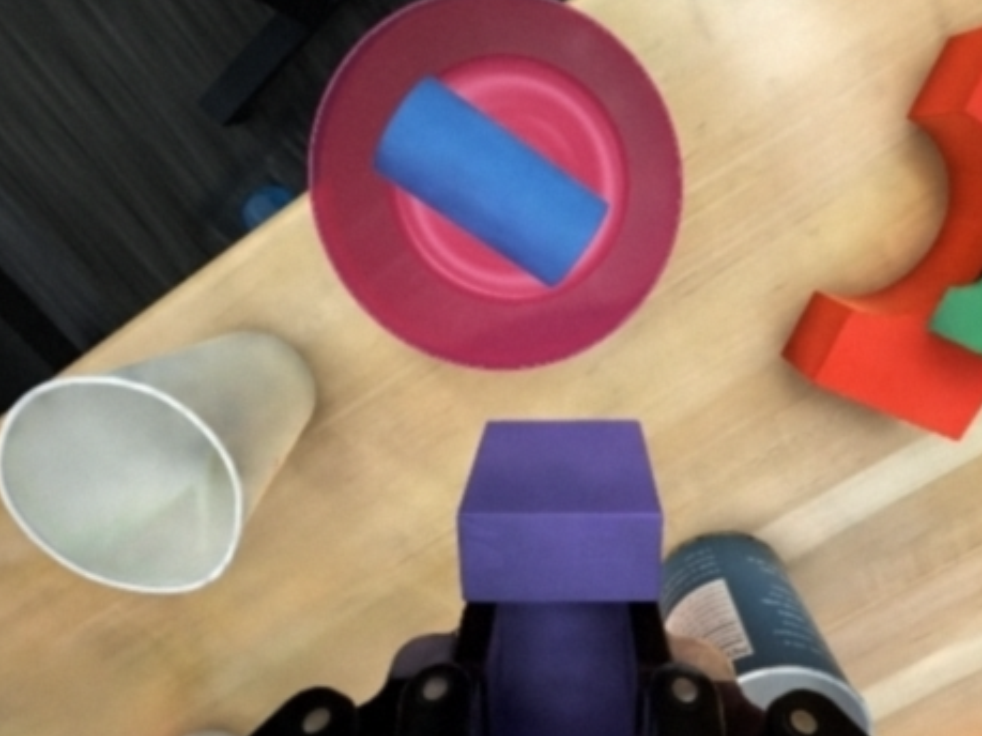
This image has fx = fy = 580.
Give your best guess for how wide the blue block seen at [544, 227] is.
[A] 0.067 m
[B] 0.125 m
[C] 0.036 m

[C]

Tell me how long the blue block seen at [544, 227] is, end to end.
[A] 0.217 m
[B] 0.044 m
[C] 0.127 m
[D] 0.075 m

[D]

